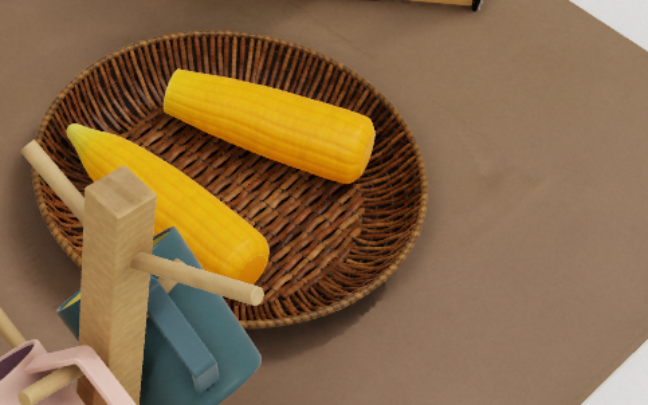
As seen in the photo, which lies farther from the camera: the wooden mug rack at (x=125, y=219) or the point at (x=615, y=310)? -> The point at (x=615, y=310)
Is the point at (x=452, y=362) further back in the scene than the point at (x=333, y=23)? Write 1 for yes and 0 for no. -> 0
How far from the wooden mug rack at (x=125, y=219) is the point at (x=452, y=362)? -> 1.4 feet
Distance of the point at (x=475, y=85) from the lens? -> 4.7 feet
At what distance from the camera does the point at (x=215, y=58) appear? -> 4.6 feet
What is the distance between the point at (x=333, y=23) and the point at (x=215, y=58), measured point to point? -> 0.4 feet
